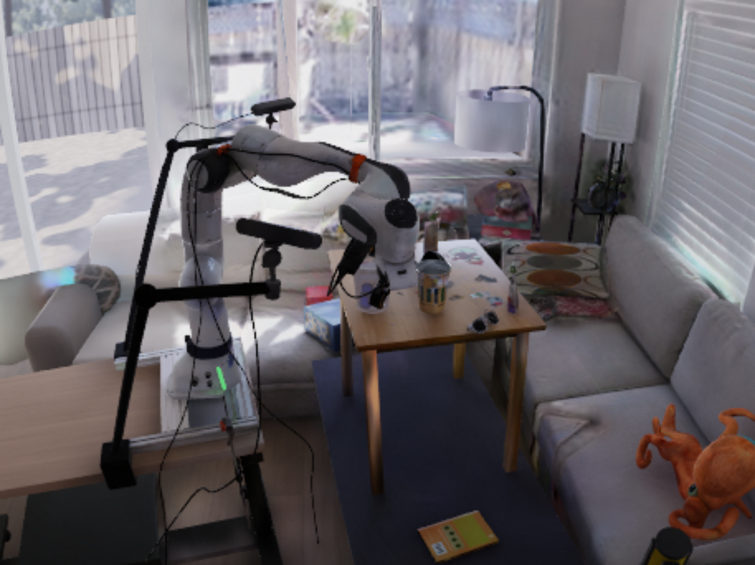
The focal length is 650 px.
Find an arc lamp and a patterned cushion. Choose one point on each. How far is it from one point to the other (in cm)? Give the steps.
Arc lamp: at (474, 113), depth ≈ 288.9 cm
Patterned cushion: at (570, 265), depth ≈ 291.9 cm
Difference in the image plane ≈ 83.9 cm
Depth difference = 291.9 − 288.9 = 3.0 cm
Straight-line distance = √(difference in the image plane² + depth difference²) = √(83.9² + 3.0²) = 84.0 cm
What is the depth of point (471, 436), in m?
2.153
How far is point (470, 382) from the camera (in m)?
2.419
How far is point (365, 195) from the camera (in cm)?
131.6
